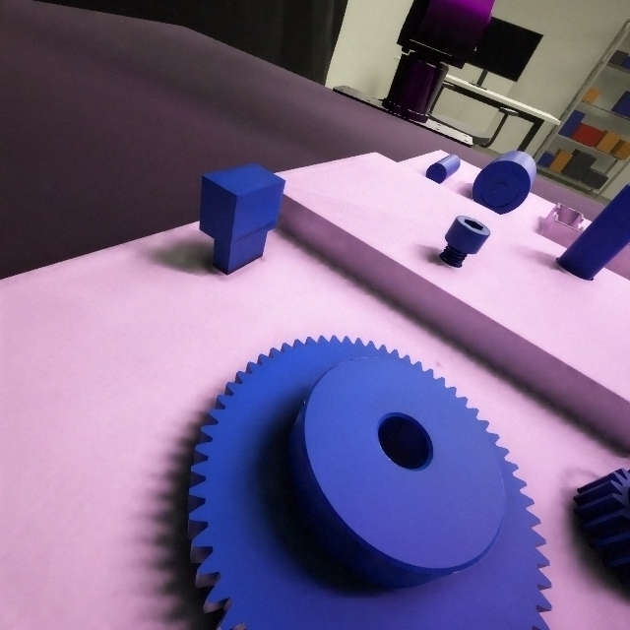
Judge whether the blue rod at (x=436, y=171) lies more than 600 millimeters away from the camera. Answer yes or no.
No.

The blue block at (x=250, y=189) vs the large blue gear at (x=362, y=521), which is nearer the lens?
That would be the large blue gear.

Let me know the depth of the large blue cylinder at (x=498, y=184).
Approximately 207 millimeters.

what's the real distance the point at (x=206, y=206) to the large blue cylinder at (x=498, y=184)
I'd say 194 millimeters.

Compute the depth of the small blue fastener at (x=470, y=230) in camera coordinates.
106 millimeters from the camera.

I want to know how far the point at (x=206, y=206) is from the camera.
Looks like 88 millimeters.

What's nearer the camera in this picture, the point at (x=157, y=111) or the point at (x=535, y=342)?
The closer one is the point at (x=535, y=342).

